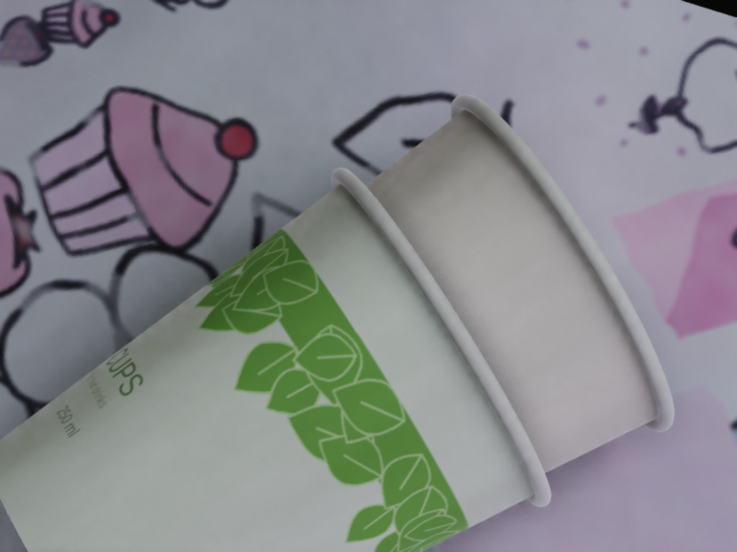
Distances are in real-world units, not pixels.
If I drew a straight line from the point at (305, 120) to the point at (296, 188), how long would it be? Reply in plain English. About 1.5 cm.
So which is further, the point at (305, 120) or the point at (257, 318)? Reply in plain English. The point at (305, 120), I'd say.
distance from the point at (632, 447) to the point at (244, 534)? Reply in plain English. About 9.5 cm, straight-line.
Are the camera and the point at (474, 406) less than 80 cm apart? yes
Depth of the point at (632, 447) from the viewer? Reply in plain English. That's 41.4 cm.
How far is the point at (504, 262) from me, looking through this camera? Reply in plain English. Looks like 35.6 cm.
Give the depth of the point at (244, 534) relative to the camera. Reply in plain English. Maybe 35.5 cm.
